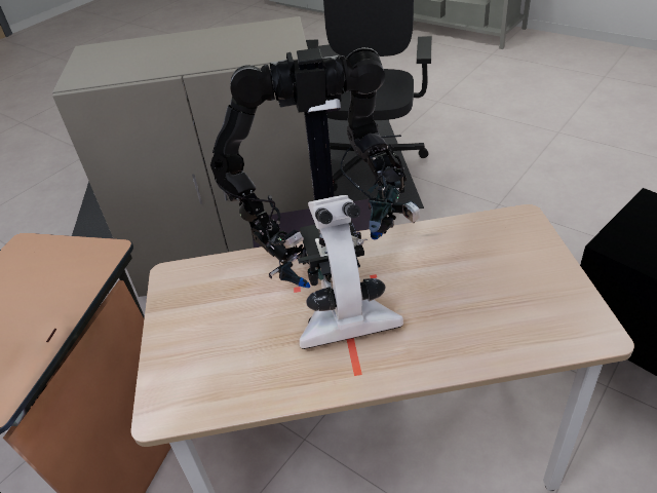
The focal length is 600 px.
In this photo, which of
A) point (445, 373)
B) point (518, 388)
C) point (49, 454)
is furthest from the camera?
point (518, 388)

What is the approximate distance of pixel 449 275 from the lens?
5.439 feet

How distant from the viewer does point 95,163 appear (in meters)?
2.245

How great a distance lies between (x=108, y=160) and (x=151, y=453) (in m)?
1.073

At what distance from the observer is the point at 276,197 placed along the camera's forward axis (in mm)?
2449

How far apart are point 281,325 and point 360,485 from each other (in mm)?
772

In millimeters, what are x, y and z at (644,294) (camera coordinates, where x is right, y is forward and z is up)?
(1078, 2041, -163)

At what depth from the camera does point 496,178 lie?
3.228 metres

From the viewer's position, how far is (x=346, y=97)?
10.018ft

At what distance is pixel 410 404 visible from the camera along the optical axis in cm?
222.6

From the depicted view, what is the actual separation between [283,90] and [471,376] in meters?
0.849

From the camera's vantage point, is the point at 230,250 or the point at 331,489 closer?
the point at 331,489

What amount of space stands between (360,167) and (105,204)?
1513 mm

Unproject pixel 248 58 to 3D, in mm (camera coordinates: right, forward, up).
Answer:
(-284, 2137, 674)

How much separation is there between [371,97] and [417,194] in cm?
158.7

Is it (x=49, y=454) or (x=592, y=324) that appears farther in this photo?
(x=49, y=454)

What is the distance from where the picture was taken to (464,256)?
5.613 ft

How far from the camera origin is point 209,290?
169.7cm

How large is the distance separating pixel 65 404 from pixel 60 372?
0.327 ft

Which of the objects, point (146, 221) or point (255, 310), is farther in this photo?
point (146, 221)

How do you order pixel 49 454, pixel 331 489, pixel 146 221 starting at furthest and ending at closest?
pixel 146 221
pixel 331 489
pixel 49 454

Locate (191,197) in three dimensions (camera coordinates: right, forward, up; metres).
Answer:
(-0.550, 2.398, 0.196)

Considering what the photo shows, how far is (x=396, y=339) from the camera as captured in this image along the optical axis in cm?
150.6
